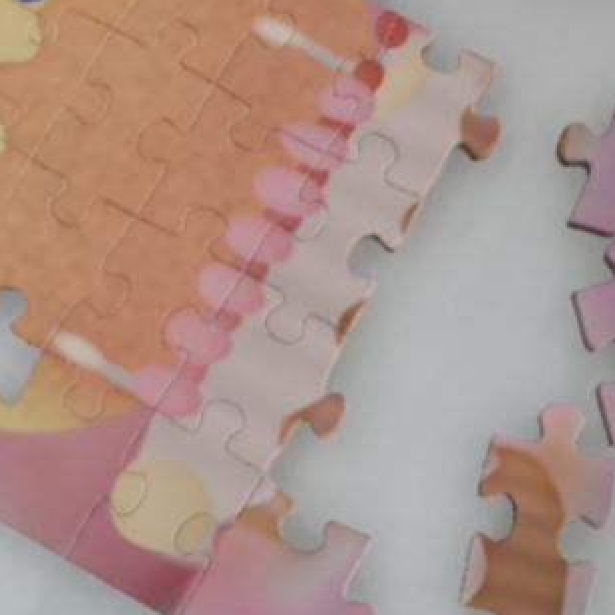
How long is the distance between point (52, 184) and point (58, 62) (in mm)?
17

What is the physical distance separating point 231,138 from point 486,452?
51mm

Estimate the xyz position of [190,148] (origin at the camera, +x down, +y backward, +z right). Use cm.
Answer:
(-2.0, -12.5, -1.5)

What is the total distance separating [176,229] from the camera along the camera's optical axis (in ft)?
0.398

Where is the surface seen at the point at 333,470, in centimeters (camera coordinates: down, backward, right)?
(2.0, -11.3, 0.3)

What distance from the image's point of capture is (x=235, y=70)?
0.127m

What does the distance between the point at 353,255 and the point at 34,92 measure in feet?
0.151

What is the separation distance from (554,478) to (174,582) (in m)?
0.047

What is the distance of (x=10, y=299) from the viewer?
0.124 metres

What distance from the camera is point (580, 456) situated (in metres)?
0.108

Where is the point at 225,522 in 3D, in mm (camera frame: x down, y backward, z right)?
(26, -110, -10)

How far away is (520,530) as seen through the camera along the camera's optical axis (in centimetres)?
10.6

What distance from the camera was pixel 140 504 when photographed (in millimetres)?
112

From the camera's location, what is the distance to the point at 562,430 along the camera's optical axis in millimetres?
109

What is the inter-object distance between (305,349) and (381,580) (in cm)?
3.0

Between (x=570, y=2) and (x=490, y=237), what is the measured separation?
0.035 meters

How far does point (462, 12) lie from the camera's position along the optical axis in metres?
0.129

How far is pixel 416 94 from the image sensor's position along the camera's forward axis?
0.123 m
